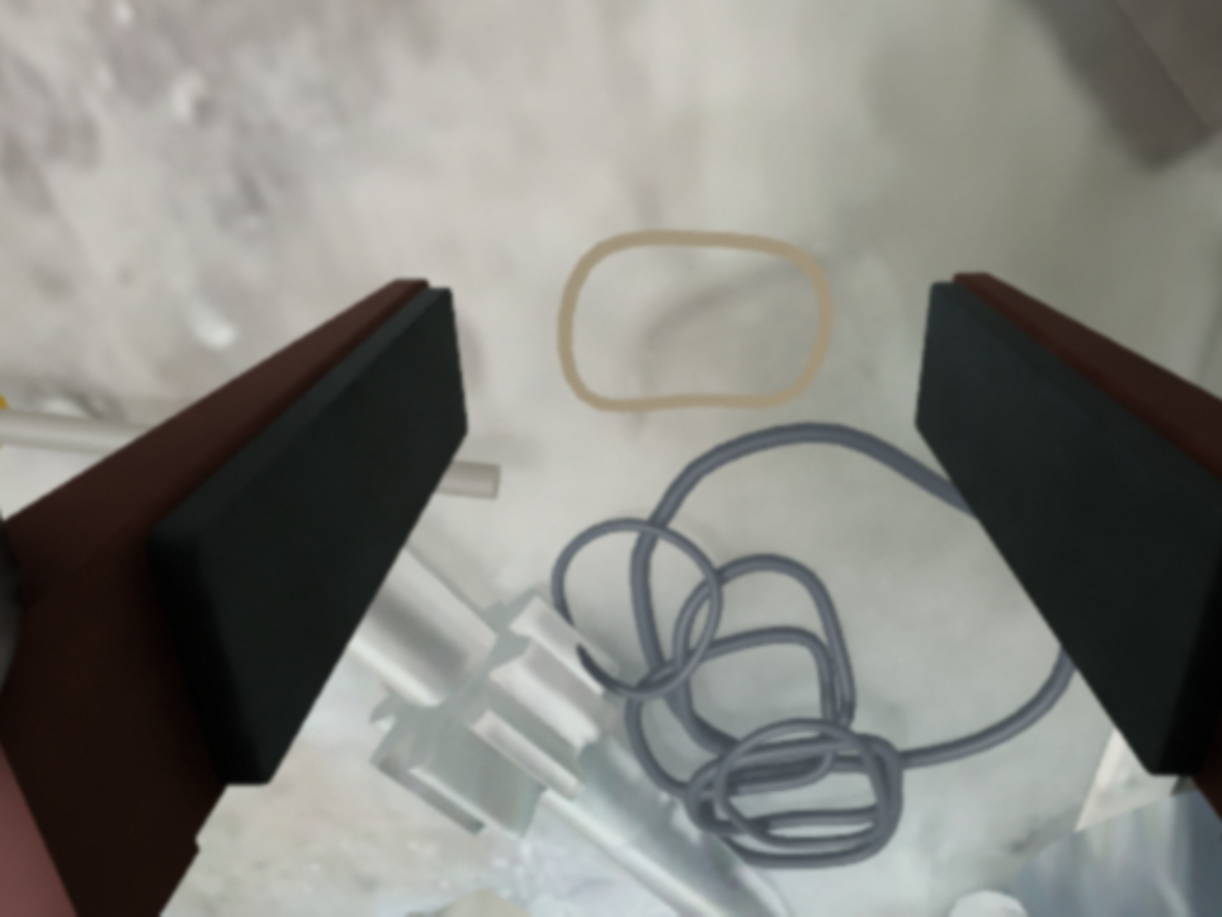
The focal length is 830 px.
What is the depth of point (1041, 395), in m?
0.070
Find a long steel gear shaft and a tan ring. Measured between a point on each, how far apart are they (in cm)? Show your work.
Long steel gear shaft: at (448, 731), depth ≈ 13.8 cm
Tan ring: at (811, 269), depth ≈ 12.8 cm
Offset across the image ≈ 9.6 cm
Depth offset = 13.8 - 12.8 = 1.0 cm
Straight-line distance = √(offset across the image² + depth offset²) = √(9.6² + 1.0²) = 9.7 cm
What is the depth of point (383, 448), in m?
0.077
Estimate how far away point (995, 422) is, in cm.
8.1
